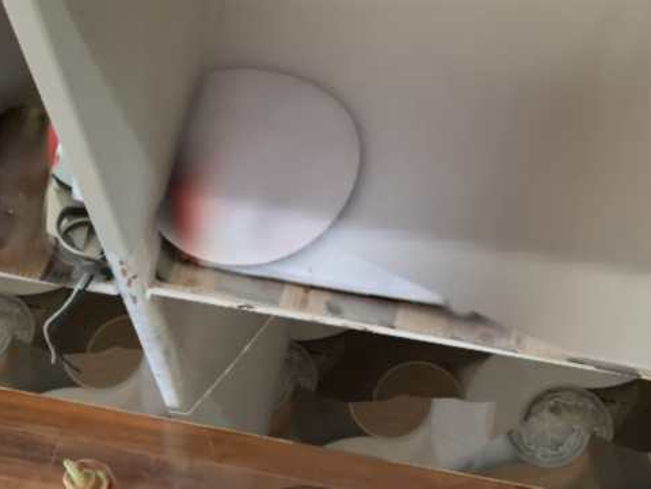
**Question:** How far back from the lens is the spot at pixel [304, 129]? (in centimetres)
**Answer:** Roughly 93.5cm.

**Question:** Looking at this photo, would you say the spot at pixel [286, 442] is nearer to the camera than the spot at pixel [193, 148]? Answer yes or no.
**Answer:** No.

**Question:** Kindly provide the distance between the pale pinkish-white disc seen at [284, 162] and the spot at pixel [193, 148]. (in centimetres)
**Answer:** Roughly 6.1cm.

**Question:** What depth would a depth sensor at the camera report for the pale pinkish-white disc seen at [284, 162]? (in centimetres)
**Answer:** Roughly 92.5cm.

